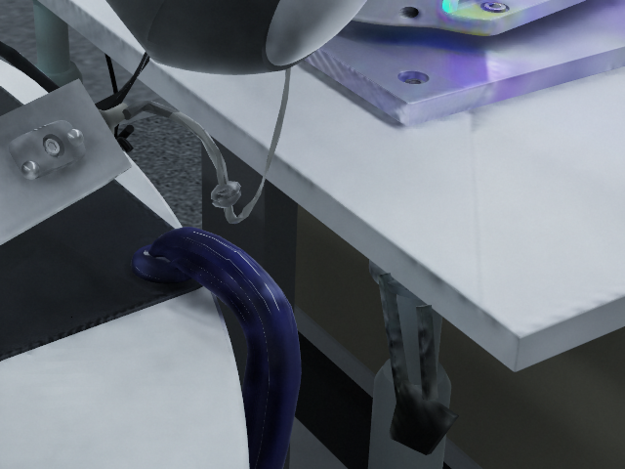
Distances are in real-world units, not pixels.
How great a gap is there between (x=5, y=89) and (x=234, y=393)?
1.054 feet

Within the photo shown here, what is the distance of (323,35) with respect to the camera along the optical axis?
1.355 feet

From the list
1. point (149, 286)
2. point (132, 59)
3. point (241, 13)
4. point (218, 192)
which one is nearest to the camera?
point (241, 13)

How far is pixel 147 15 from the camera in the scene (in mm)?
389

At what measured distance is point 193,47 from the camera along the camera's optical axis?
1.303 feet

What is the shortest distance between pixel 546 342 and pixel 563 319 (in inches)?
0.49

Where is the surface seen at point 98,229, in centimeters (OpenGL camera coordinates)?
(-10.5, 0.3, -67.0)

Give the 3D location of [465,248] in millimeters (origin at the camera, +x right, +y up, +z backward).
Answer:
(70, -7, -625)

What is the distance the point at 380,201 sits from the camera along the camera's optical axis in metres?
0.659

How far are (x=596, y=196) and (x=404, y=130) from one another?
112 millimetres

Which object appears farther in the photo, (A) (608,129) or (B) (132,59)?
(B) (132,59)

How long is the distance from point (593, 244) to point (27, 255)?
266mm

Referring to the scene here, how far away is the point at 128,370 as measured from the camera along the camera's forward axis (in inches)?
22.63

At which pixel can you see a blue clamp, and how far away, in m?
(280, 338), 0.596 m

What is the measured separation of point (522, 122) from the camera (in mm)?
738

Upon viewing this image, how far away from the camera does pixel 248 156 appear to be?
72.2 cm

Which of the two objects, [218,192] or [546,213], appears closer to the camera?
[218,192]

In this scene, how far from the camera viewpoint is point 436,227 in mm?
641
